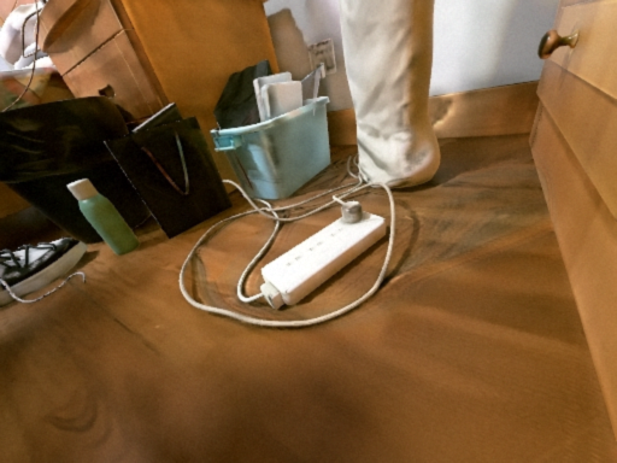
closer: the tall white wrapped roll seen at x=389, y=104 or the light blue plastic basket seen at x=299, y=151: The tall white wrapped roll.
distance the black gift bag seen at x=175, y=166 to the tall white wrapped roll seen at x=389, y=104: 435 mm.
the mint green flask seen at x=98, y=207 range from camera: 472 mm.
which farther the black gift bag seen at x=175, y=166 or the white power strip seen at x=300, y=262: The black gift bag.
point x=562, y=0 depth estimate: 387 mm.
